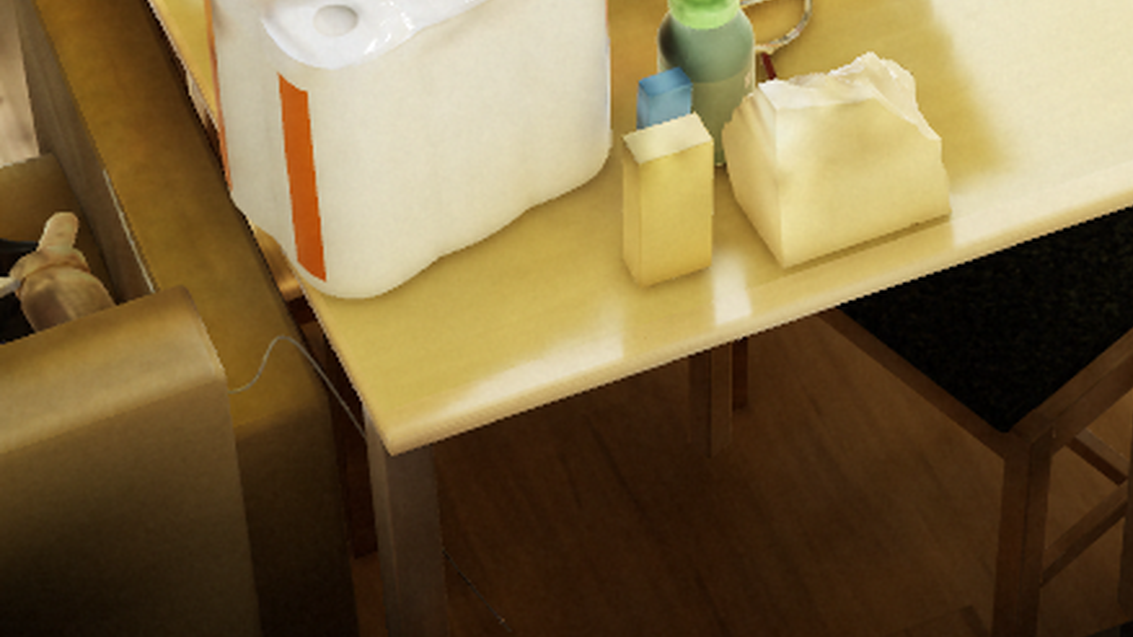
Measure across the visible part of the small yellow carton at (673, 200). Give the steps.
Real size ≈ 7.7 cm
Edges: (624, 200), (711, 200)
Apparent size = 711 - 624 = 87 px
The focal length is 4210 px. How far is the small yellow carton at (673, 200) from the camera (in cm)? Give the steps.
Depth = focal length · real size / apparent size = 4210 · 7.7 / 87 = 372.6 cm
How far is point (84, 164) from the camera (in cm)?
412.4
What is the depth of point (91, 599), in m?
3.737
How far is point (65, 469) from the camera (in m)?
3.585
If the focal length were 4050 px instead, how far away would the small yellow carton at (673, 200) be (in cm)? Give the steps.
Depth = focal length · real size / apparent size = 4050 · 7.7 / 87 = 358.4 cm
